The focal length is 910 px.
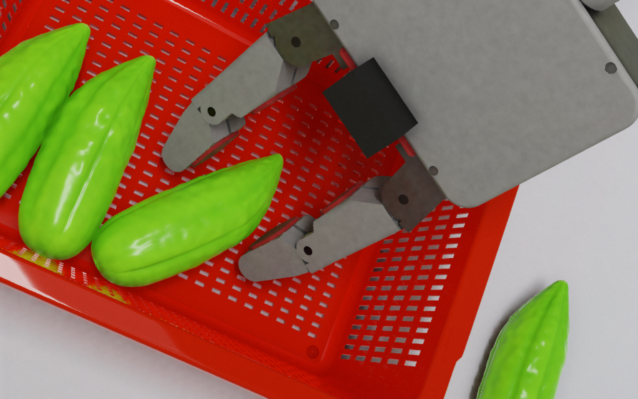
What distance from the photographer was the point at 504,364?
0.609m

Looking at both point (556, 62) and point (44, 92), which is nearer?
point (556, 62)

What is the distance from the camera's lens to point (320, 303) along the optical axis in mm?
610

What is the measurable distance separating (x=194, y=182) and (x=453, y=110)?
18.5 centimetres

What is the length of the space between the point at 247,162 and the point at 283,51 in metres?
0.109

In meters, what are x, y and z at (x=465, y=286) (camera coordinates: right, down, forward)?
(0.085, 0.051, 0.528)

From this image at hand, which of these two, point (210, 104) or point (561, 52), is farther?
point (210, 104)

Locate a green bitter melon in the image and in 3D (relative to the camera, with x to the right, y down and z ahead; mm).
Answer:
(189, 214), at (-77, 9, 535)

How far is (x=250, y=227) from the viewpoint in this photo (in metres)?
0.558

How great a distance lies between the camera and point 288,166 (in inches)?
24.21

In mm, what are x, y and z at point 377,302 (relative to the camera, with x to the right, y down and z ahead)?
(38, 66, 587)

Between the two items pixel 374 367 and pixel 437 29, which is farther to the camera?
pixel 374 367

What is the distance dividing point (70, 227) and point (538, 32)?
10.88 inches

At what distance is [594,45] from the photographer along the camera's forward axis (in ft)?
1.302

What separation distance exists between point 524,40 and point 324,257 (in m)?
0.181

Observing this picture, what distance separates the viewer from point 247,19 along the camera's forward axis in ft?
1.995

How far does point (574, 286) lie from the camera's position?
0.684m

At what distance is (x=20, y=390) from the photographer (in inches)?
21.02
